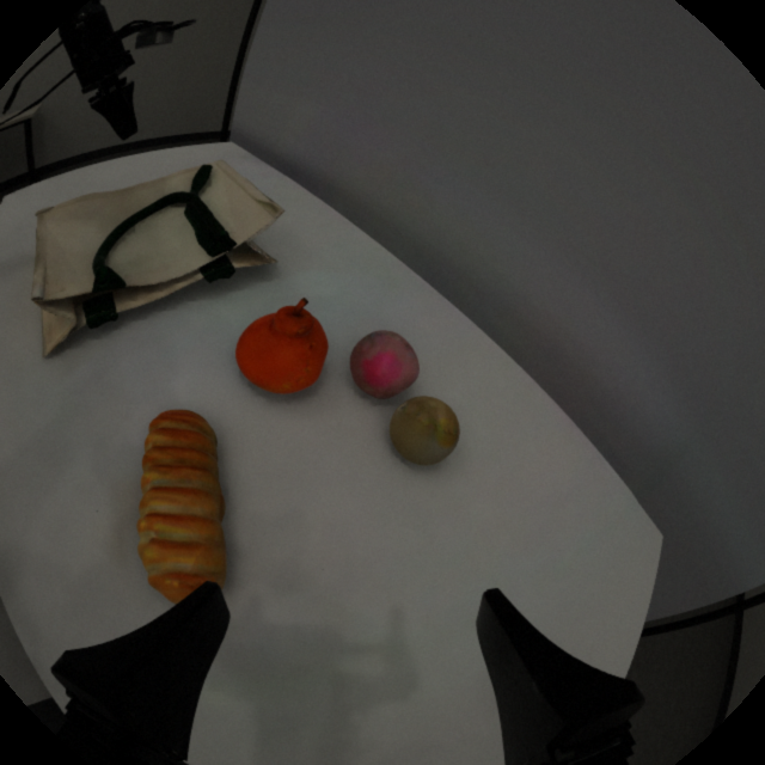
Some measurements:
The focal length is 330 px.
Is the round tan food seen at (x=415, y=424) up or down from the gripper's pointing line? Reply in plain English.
To aim directly at the round tan food seen at (x=415, y=424), the end effector must shift, in its own frame, up.
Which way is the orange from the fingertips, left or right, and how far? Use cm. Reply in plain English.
For the fingers to line up with the orange, the hand should shift 6.1 cm left.
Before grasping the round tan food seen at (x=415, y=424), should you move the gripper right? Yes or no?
yes
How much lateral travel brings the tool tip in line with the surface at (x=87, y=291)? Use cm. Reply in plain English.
The TCP must translate sideways to align with the surface at (x=87, y=291), by 28.4 cm left.
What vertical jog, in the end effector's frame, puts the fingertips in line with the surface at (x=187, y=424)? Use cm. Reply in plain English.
For the arm to point straight at the surface at (x=187, y=424), its up/down shift in the gripper's own frame is 3.4 cm up.
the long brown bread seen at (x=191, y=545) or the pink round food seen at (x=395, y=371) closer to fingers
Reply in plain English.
In the comparison of the long brown bread and the pink round food seen at (x=395, y=371), the gripper's nearest is the long brown bread.
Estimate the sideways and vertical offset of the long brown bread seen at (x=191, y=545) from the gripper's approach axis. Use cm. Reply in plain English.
To center the long brown bread seen at (x=191, y=545) on the tool axis, the gripper moves 11.2 cm left and 3.2 cm down.
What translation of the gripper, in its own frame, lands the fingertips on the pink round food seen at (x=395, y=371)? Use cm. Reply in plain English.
In the end effector's own frame, reaching the pink round food seen at (x=395, y=371) takes a move of 2.5 cm right, 6.3 cm up and 22.6 cm forward.
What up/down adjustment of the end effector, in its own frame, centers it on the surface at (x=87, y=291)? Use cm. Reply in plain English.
The up/down offset of the surface at (x=87, y=291) from the tool axis, in the gripper frame, is 15.6 cm up.
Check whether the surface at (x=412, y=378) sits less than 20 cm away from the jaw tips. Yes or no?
no
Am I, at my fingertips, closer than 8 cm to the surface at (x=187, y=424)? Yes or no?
no
